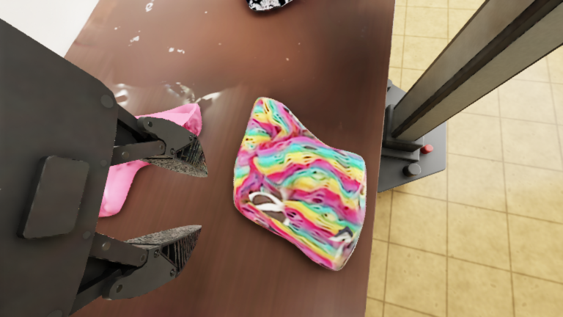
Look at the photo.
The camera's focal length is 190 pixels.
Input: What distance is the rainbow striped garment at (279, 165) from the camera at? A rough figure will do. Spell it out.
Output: thirty centimetres
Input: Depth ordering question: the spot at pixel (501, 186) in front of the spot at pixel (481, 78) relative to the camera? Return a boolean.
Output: false
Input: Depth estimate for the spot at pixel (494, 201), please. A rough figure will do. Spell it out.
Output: one hundred four centimetres
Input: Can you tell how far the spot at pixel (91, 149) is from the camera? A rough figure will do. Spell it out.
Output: six centimetres
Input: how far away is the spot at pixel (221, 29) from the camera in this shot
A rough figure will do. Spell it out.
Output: forty-seven centimetres
